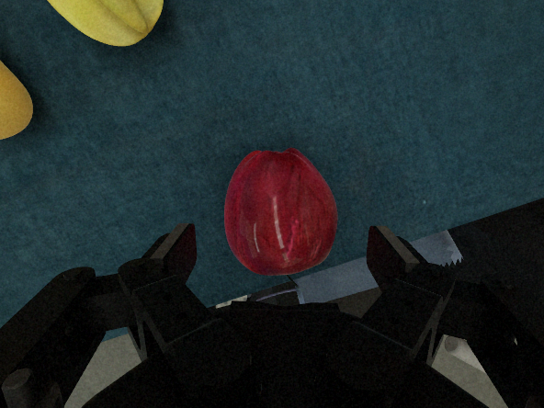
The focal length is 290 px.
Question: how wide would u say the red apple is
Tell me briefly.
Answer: Somewhere near 7.7 cm.

